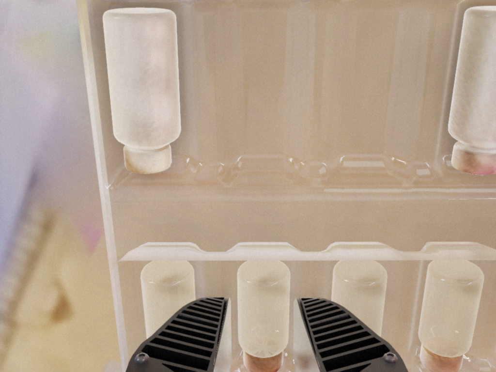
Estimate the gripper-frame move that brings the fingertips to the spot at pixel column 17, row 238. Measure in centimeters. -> The move is 9.2 centimeters left, 2.4 centimeters up and 2.1 centimeters forward.
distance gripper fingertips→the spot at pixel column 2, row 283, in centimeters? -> Approximately 10.4 centimeters.
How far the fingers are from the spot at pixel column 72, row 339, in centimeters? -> I'd put it at 8.5 centimeters.
